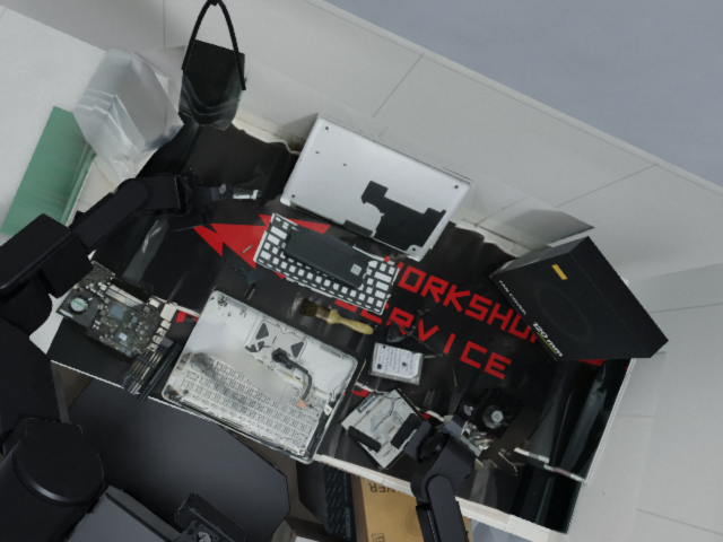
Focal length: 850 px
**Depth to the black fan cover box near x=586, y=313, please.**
Looks like 1.58m.

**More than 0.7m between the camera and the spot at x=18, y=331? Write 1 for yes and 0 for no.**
1

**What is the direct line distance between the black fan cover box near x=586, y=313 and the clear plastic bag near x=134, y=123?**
Close to 0.95m.

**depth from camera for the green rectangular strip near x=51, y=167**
About 1.68m.

